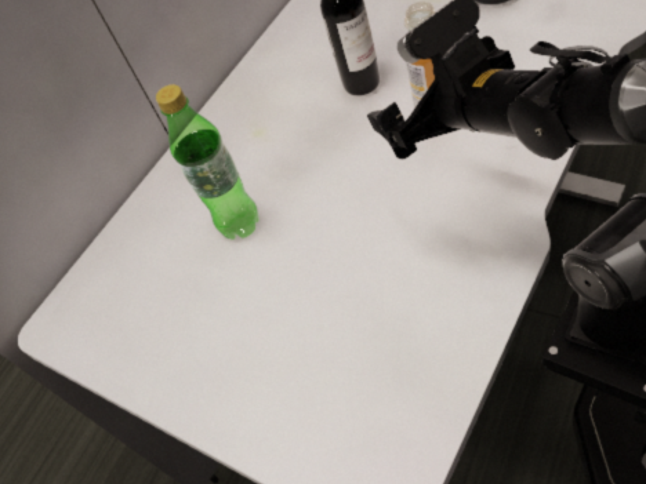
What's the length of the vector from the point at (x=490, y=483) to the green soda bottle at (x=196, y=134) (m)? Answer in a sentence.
The distance from the point at (x=490, y=483) to the green soda bottle at (x=196, y=134) is 0.99 m.
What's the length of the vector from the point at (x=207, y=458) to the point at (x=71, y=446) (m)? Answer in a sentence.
The distance from the point at (x=207, y=458) to the point at (x=71, y=446) is 0.42 m.
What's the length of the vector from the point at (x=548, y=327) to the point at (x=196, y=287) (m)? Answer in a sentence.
The distance from the point at (x=548, y=327) to the point at (x=196, y=287) is 0.95 m.
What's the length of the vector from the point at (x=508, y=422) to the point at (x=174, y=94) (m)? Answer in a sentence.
The distance from the point at (x=508, y=422) to the point at (x=174, y=94) is 1.05 m.
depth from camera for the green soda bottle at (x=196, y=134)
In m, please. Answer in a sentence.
Relative to the camera, the green soda bottle at (x=196, y=134) sits at a depth of 0.78 m.
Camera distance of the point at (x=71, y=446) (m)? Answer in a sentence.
From where the picture was taken, the point at (x=71, y=446) is about 1.65 m away.
